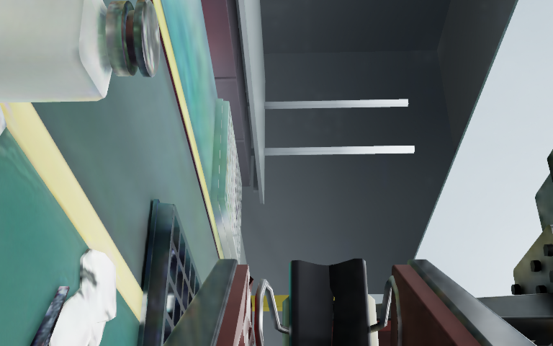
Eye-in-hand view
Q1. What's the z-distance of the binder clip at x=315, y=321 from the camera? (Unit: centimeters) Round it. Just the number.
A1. 13

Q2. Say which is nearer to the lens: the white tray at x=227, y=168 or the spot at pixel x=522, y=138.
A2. spot at pixel x=522, y=138

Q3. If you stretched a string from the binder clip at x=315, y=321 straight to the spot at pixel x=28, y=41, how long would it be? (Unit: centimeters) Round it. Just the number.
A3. 24

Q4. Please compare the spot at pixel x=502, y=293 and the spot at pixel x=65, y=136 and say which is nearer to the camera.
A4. spot at pixel x=65, y=136

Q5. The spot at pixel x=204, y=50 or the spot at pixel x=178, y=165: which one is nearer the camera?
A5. spot at pixel x=178, y=165

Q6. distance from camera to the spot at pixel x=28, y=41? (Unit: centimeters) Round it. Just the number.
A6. 31

